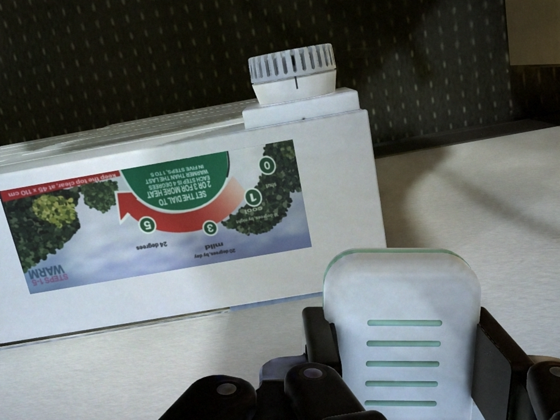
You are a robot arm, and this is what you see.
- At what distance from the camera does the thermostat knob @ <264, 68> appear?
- About 37.5 centimeters
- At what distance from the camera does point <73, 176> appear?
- About 37.6 centimeters
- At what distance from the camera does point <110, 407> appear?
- About 30.6 centimeters
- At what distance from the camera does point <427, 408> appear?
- About 15.6 centimeters
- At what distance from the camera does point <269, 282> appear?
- About 39.4 centimeters
